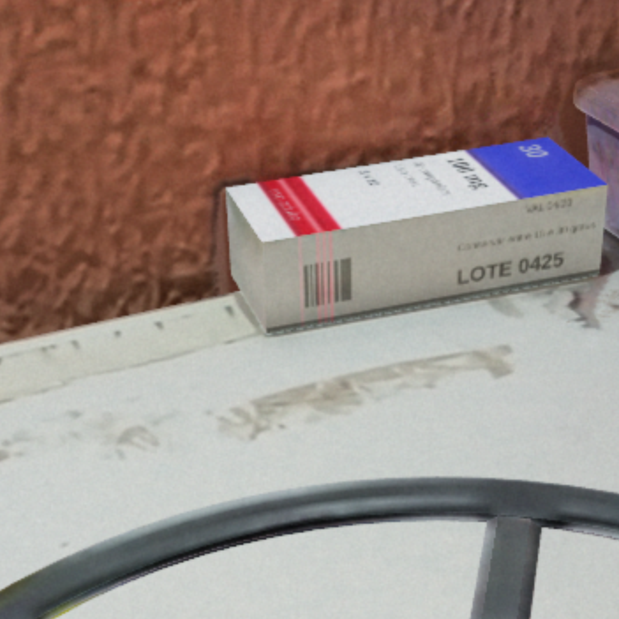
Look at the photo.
I'd like the distance from the camera to the point at (283, 274). In cm, please. Number only.
42.8
I'd like the distance from the camera to the point at (205, 549). In cm, please. Number only.
10.9
I'd like the distance from the camera to the point at (561, 217). In cm, please. Number only.
44.9
I'd like the distance from the camera to the point at (440, 230). In cm, please. Number only.
43.8
I'd like the distance from the camera to the point at (355, 290). In cm, please. Number only.
43.8
I'd like the distance from the camera to the point at (443, 242). In cm, please. Number only.
44.0
